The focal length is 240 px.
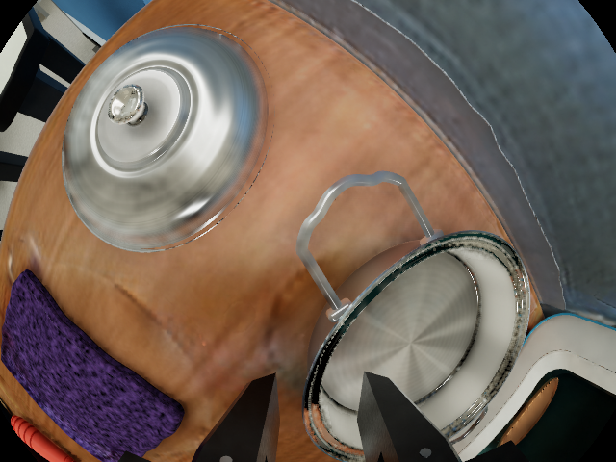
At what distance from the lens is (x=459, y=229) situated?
0.094 m

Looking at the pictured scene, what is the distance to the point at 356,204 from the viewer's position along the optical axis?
85mm

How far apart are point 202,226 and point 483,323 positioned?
0.135 metres

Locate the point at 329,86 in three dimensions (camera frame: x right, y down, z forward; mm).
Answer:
(8, -54, 80)

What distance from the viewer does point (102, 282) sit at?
0.235 feet

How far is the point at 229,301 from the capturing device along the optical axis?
0.081 meters

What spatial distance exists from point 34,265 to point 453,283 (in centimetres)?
20.0

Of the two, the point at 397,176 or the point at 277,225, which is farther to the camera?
the point at 277,225

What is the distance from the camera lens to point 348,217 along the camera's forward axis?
0.085 meters

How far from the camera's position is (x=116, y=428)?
69 mm

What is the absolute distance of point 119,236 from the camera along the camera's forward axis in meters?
0.068

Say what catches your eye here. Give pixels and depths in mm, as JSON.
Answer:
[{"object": "purple cloth", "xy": [55, 345], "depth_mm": 62}, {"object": "silver lid", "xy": [166, 125], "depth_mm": 63}, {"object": "silver pot", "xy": [419, 318], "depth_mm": 93}]

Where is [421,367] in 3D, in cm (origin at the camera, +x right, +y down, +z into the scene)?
(5.4, 6.5, 9.6)

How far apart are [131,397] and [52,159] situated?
112mm

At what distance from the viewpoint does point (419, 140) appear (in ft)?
0.288

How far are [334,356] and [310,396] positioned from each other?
1.14 inches
